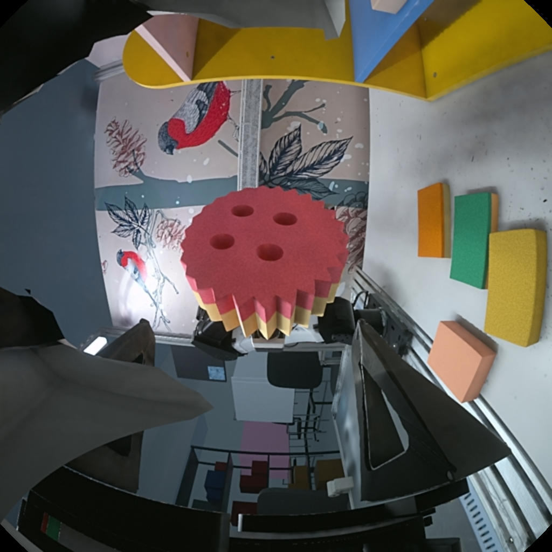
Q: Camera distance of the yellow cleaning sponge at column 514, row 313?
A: 6.7 inches
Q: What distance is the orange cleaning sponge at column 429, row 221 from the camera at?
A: 13.5 inches
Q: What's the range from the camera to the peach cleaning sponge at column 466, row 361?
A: 9.2 inches
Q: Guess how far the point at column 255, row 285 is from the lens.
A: 4.9 inches
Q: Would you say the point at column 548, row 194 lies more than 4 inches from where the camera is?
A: Yes
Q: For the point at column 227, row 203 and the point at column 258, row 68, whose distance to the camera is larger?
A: The point at column 258, row 68
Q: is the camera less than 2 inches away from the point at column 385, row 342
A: No
